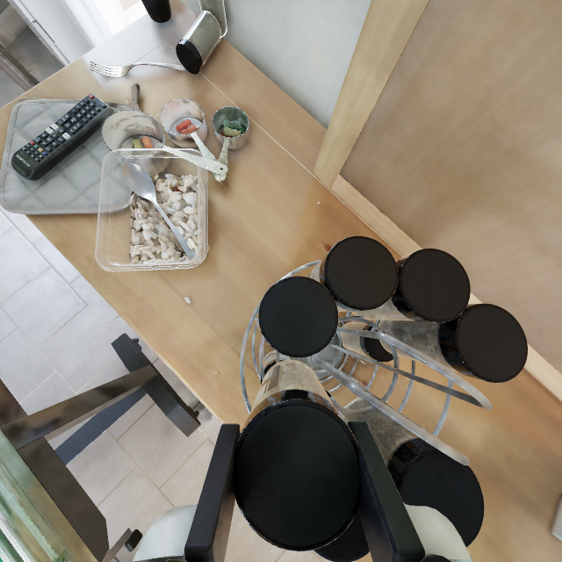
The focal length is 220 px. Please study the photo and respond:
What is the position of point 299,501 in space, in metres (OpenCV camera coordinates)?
(0.006, 0.072, 0.071)

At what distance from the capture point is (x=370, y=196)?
34.2 cm

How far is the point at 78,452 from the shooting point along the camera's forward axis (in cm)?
93.4

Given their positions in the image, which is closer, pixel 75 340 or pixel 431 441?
pixel 431 441

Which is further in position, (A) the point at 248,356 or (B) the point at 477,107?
(A) the point at 248,356

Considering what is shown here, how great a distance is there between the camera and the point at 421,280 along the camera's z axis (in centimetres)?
12.8

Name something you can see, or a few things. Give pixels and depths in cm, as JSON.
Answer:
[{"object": "large metal measuring cup", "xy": [126, 121], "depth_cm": 35.1}, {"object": "small metal measuring cup", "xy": [231, 111], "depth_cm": 38.5}]

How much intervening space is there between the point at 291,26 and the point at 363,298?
478 mm

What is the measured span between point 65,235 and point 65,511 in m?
0.54

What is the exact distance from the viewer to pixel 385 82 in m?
0.22

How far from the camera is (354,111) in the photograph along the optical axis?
26.6cm

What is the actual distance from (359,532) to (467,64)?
0.32 m

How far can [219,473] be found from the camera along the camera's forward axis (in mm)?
66

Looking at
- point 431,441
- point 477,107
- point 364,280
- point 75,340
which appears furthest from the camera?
point 75,340

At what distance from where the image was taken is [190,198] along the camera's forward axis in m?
0.33

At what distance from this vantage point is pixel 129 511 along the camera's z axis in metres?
1.03

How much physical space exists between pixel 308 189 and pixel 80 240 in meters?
0.39

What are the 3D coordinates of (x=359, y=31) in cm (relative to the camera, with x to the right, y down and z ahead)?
(10.5, -33.4, 29.3)
